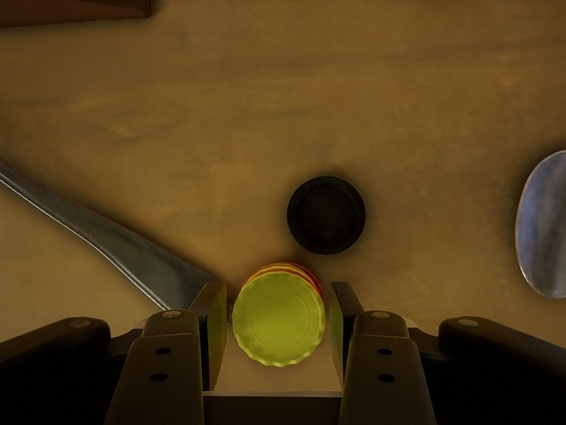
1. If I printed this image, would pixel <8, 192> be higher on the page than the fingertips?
Yes.
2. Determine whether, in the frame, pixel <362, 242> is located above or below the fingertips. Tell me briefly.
In the frame, pixel <362, 242> is above the fingertips.
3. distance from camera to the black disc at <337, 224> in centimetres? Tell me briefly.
That's 17.6 cm.
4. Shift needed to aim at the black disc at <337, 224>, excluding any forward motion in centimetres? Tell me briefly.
I'd say 2.4 cm right and 2.6 cm up.
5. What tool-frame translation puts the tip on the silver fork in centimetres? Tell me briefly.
4.4 cm left, 0.2 cm up and 3.3 cm forward to get there.
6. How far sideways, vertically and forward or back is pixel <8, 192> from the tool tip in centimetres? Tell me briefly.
Should be 11.4 cm left, 3.9 cm up and 3.8 cm forward.
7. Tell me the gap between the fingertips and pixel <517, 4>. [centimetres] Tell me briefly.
The gap is 15.7 cm.
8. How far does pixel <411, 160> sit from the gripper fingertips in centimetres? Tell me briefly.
Around 8.5 cm to pixel <411, 160>.
